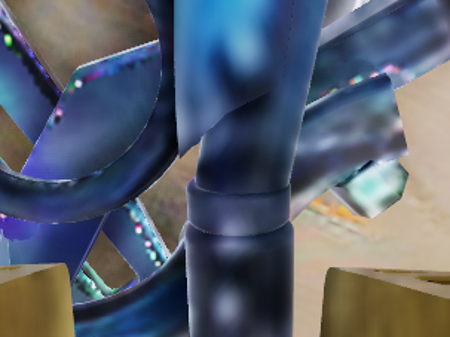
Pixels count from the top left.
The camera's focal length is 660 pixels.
The lateral correction needed for the spot at pixel (403, 143) is to the right.
The lateral offset of the spot at pixel (88, 30) from the gripper fingertips is 1.9 cm left.
The horizontal and vertical correction to target the spot at pixel (285, 169) is 1.2 cm right and 2.0 cm up.
The fingertips would draw level with the spot at pixel (403, 143) after a forward move of 1.7 cm.
The up/down offset of the spot at pixel (403, 143) from the tool axis, in the gripper frame, is 2.1 cm up.
